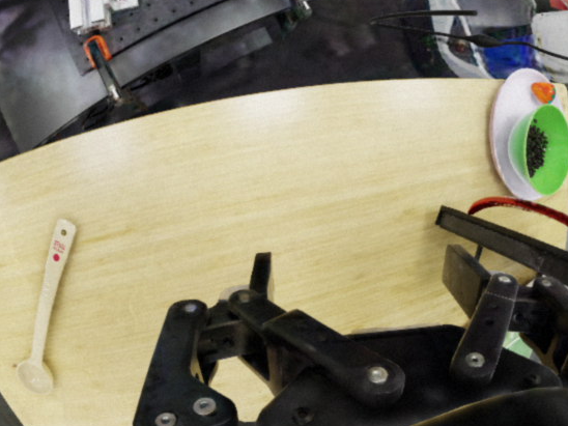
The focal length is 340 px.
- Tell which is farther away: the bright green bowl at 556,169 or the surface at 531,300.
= bright green bowl at 556,169
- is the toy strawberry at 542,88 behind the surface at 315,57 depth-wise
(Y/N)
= N
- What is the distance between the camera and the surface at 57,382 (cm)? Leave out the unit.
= 41.1
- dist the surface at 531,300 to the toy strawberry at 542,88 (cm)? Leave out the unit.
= 58.1
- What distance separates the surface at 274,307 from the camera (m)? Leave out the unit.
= 0.107
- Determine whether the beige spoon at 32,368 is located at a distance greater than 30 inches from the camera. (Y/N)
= N
